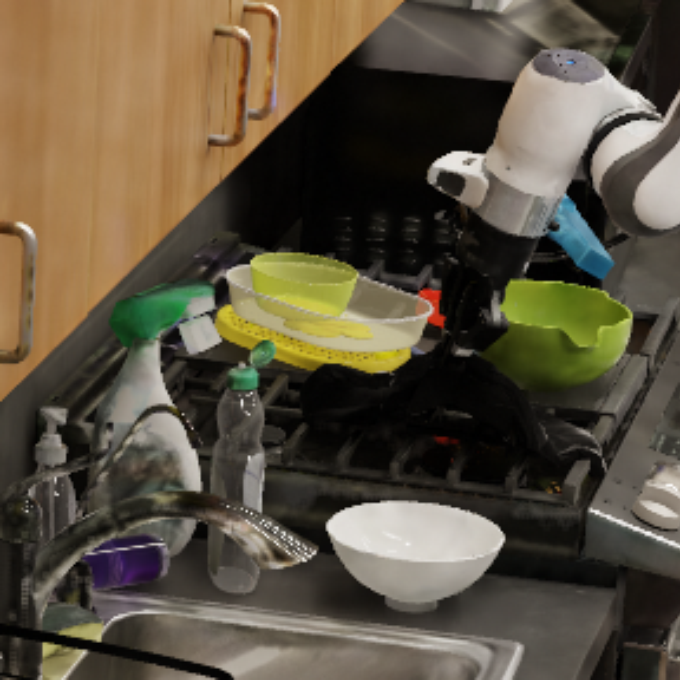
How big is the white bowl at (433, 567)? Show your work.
Real size ≈ 14.9 cm
Edges: (340, 557), (493, 557)
Size in the image = 493 - 340 = 153 px
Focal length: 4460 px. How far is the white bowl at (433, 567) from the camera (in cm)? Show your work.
Depth = focal length * real size / size in the image = 4460 * 14.9 / 153 = 434.3 cm
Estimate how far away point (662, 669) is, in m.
4.511
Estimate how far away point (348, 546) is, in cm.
432.8
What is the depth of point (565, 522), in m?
4.483
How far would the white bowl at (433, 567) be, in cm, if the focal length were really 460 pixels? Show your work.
Depth = focal length * real size / size in the image = 460 * 14.9 / 153 = 44.8 cm
